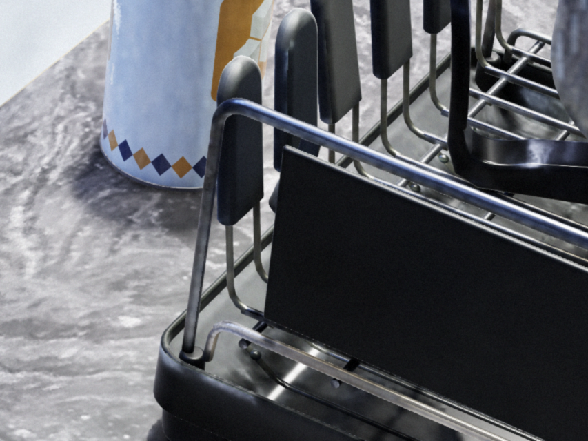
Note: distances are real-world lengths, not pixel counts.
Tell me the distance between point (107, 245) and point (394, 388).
~16.3 centimetres
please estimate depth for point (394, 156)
~112.9 centimetres
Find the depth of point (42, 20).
~152.5 centimetres
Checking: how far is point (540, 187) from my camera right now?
~110.4 centimetres
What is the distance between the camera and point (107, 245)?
~116.2 centimetres
